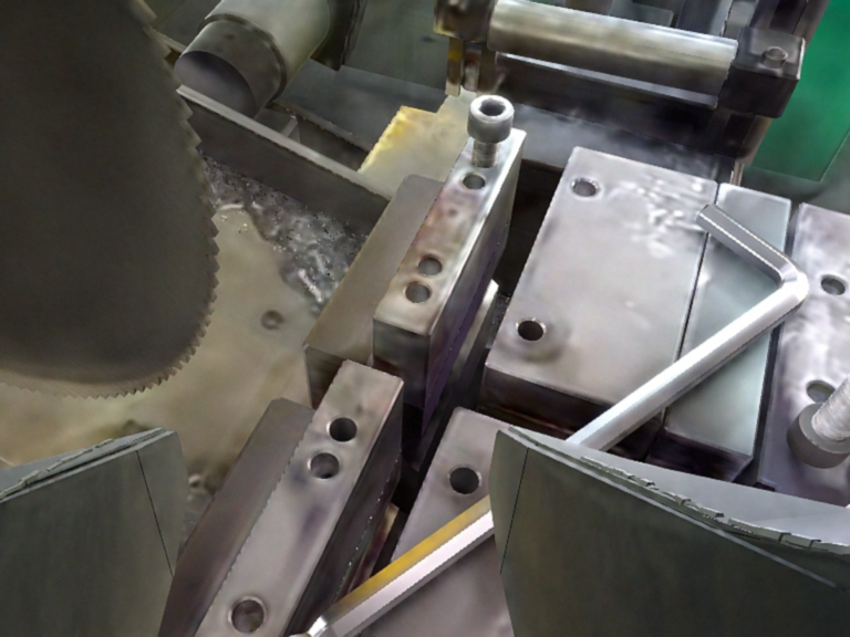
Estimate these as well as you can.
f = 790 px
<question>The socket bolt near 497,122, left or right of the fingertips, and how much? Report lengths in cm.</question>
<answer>5.0 centimeters right</answer>
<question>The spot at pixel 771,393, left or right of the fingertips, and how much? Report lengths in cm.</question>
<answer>12.5 centimeters right</answer>
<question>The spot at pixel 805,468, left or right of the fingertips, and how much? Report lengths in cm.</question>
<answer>12.6 centimeters right</answer>
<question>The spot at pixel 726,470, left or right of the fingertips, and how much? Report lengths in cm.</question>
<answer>10.9 centimeters right</answer>
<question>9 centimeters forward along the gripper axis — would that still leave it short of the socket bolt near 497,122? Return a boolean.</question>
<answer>True</answer>
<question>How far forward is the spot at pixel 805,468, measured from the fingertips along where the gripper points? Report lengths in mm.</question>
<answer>About 70 millimeters</answer>
